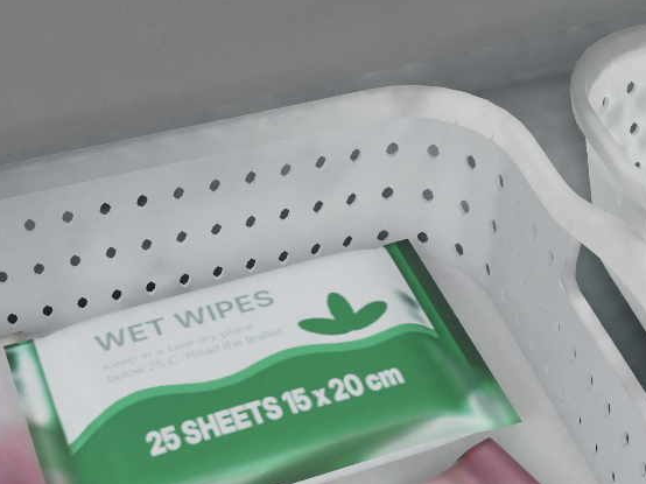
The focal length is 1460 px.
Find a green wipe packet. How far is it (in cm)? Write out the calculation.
Position in the image: (253, 391)
Edges: (36, 453), (460, 323)
Apparent size = sqrt((460 - 36)**2 + (453 - 323)**2) = 443 px
Physical size ~ 14.1 cm
Distance = focal length * physical size / apparent size = 1460 * 14.1 / 443 = 46.5 cm
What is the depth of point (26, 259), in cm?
47.0
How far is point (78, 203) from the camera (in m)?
0.465
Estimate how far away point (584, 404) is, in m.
0.443
